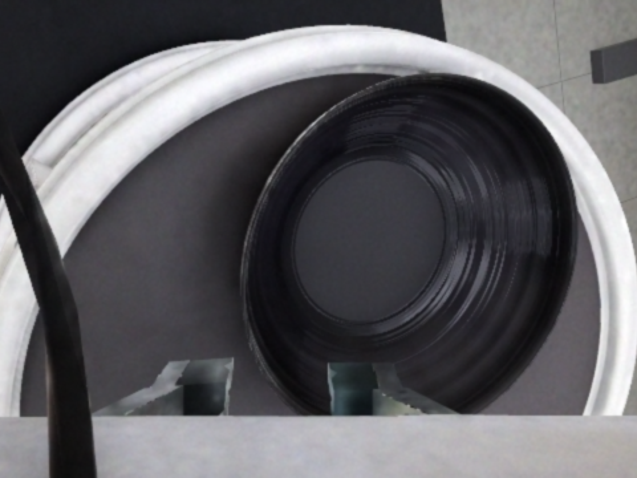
camera to the black round container at pixel [482, 211] distance pls
[inches] Leave out the unit.
12.1
How far does pixel [493, 237] lie from the point of view of this shot? [inches] Leave out the unit.
12.2
I need to know which of pixel [534, 368] and pixel [23, 420] is farther from the camera.
pixel [534, 368]
Work out how far pixel [138, 425] is from the camera's viewpoint. [inches] Leave out the unit.
5.2
Roughly how much farther back than pixel [270, 476] is pixel [490, 56]? [inches] Leave out the unit.
51.7
Depth of pixel [613, 110] from the viewer? [inches] Leave out the unit.
62.4
How far does the black round container at pixel [482, 211] sit from pixel [490, 56]? [inches] Leave out the unit.
47.5
